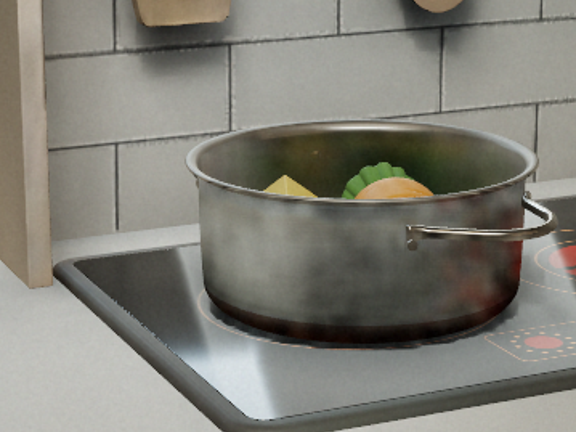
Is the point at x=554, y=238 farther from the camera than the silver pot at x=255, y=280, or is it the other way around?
point at x=554, y=238
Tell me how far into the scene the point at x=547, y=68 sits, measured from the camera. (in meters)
0.803
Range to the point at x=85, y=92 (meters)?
0.718
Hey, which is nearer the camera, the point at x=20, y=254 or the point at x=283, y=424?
point at x=283, y=424
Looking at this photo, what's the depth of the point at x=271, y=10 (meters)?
0.742
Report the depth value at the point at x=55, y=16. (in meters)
0.706
